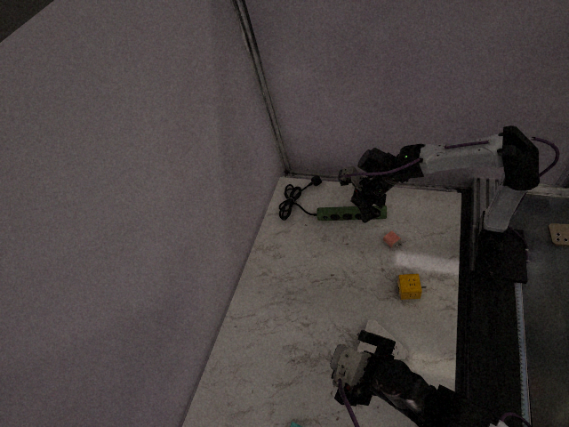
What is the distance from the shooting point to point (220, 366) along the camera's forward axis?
109.3 centimetres

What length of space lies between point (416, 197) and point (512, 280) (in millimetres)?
407

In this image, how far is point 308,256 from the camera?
1255 millimetres

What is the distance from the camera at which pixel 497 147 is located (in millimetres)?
783

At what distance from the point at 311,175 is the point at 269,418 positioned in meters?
0.932

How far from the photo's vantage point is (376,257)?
1.197 meters

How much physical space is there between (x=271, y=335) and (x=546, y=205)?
99.6cm

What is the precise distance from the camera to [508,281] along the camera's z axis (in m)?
1.058

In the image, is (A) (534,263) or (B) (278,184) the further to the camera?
(B) (278,184)

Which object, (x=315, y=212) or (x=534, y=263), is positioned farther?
(x=315, y=212)

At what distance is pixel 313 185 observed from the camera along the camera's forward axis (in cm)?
144.3

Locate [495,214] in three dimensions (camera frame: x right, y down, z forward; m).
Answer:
(0.563, 0.004, 0.946)

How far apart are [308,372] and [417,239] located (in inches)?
22.04

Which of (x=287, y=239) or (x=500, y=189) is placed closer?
(x=500, y=189)

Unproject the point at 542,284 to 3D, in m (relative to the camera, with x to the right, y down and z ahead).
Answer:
(0.752, 0.206, 1.032)

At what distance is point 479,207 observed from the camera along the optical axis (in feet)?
4.017

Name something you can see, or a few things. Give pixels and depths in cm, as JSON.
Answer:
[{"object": "green power strip", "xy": [326, 211], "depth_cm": 129.7}, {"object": "yellow cube socket", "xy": [409, 285], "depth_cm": 105.7}, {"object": "bundled black cable", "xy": [316, 182], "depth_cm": 141.9}]

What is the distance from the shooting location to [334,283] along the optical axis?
1174 mm
